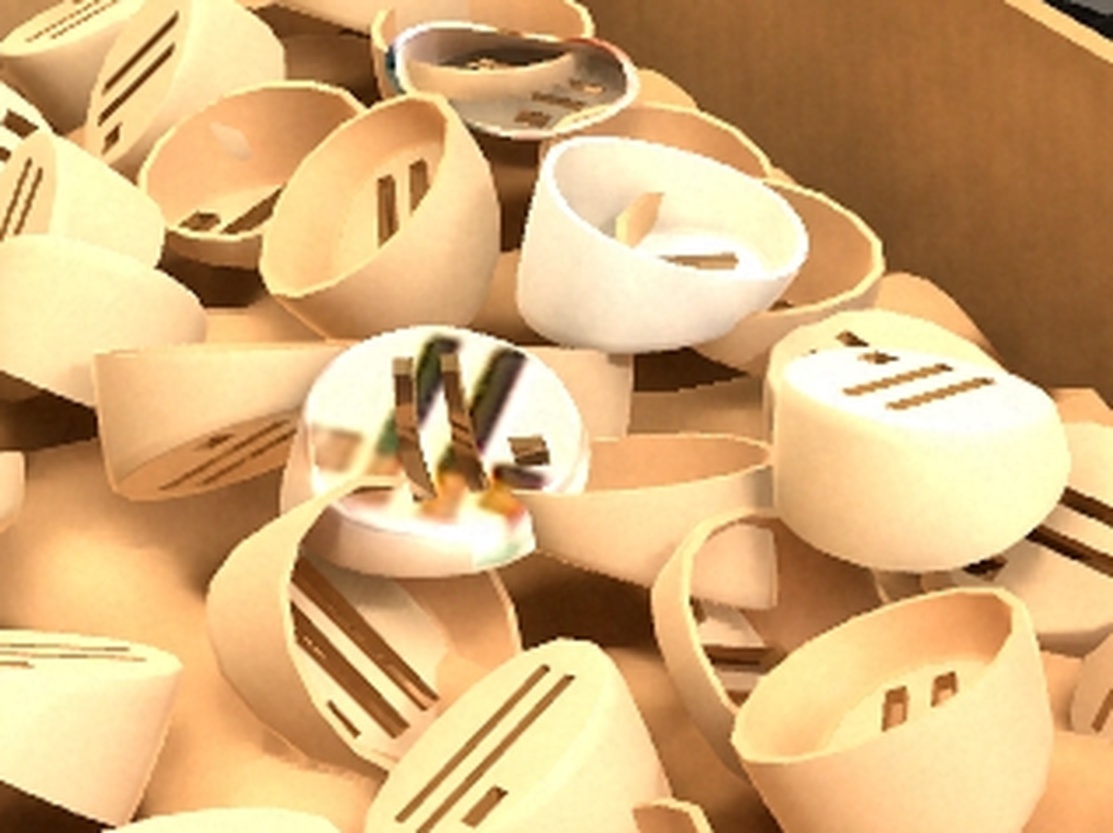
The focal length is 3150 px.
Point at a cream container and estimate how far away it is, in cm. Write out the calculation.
Position in the image: (362, 414)
Edge pixels: (294, 436), (587, 473)
Apparent span = sqrt((587 - 294)^2 + (473 - 436)^2) = 295 px
Physical span: about 5.7 cm
Depth = focal length * physical span / apparent span = 3150 * 5.7 / 295 = 60.9 cm
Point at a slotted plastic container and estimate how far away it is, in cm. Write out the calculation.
Position in the image: (719, 215)
Edge pixels: (525, 228), (790, 281)
Apparent span = sqrt((790 - 525)^2 + (281 - 228)^2) = 270 px
Physical span: about 5.6 cm
Depth = focal length * physical span / apparent span = 3150 * 5.6 / 270 = 65.3 cm
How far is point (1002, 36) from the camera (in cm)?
68.2
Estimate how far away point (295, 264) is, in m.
0.70
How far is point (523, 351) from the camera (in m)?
0.61
